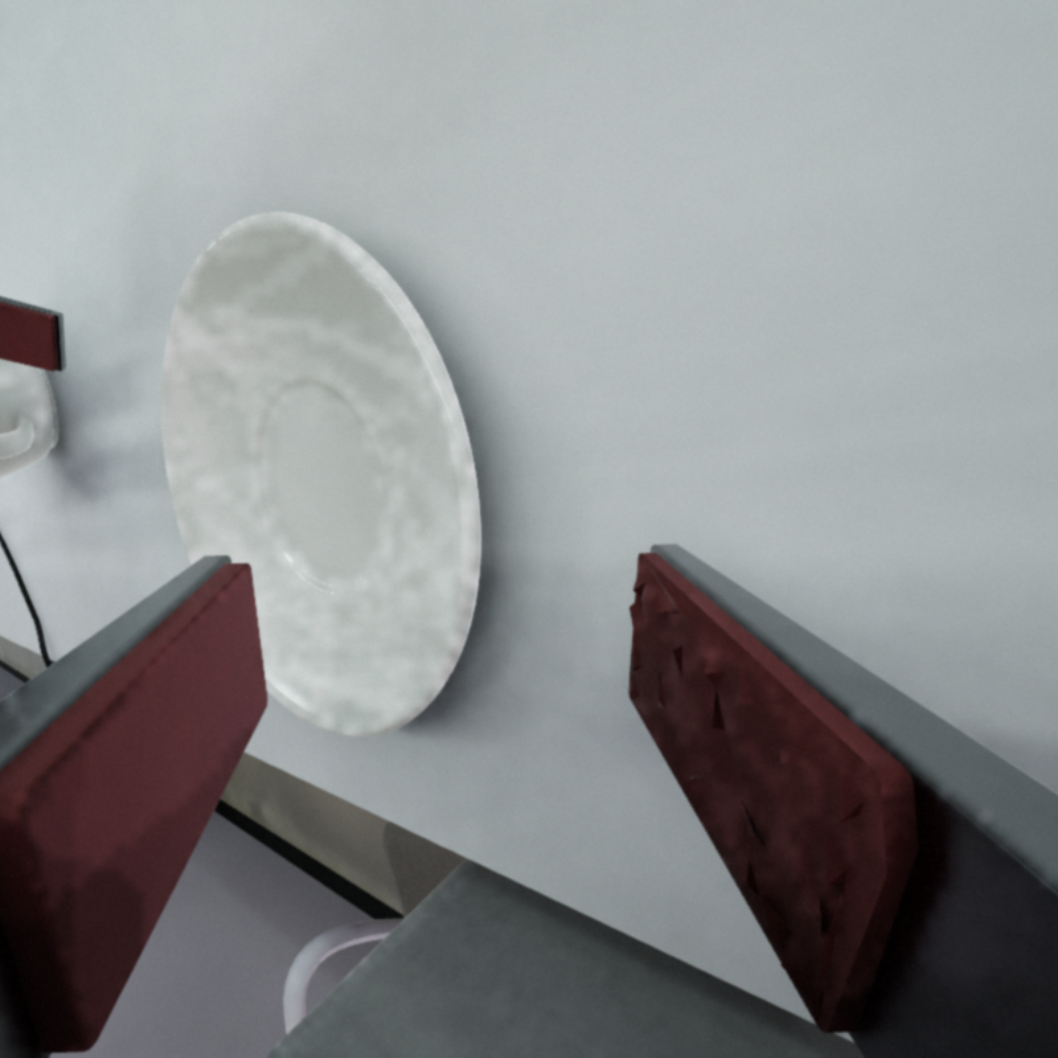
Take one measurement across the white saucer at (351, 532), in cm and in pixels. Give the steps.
Physical size ≈ 14.1 cm
Opposite edges: (256, 214), (385, 732)
Size in pixels = √((385 − 256)² + (732 − 214)²) = 534 px
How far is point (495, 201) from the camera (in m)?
0.121
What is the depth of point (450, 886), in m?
0.186
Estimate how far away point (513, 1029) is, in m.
0.137
